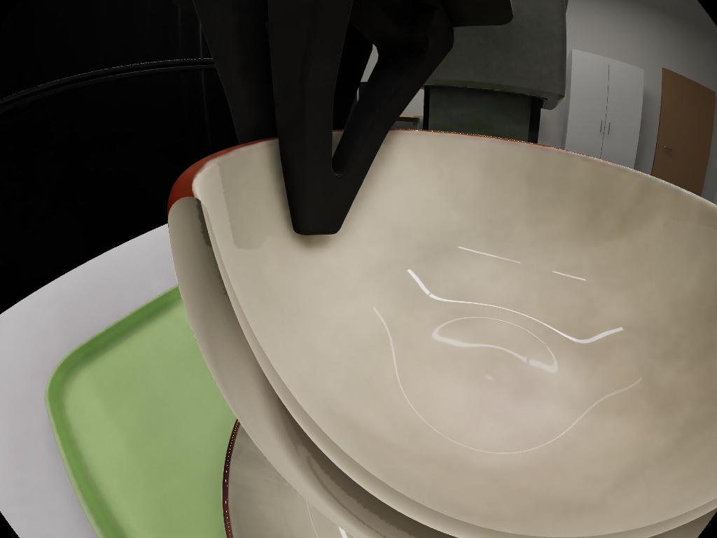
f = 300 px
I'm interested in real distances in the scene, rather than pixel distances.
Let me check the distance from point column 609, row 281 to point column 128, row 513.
The distance separating point column 609, row 281 and point column 128, row 513 is roughly 197 millimeters.
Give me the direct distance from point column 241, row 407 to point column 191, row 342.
Point column 241, row 407 and point column 191, row 342 sit about 165 millimeters from each other.
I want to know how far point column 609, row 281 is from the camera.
From the lens, point column 609, row 281 is about 72 millimeters away.
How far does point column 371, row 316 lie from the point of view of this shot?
From where the picture was taken, point column 371, row 316 is about 82 millimeters away.
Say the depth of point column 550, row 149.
Seen from the camera, point column 550, row 149 lies at a depth of 84 millimeters.
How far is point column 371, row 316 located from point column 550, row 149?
The real-world distance between point column 371, row 316 and point column 550, row 149 is approximately 85 millimeters.
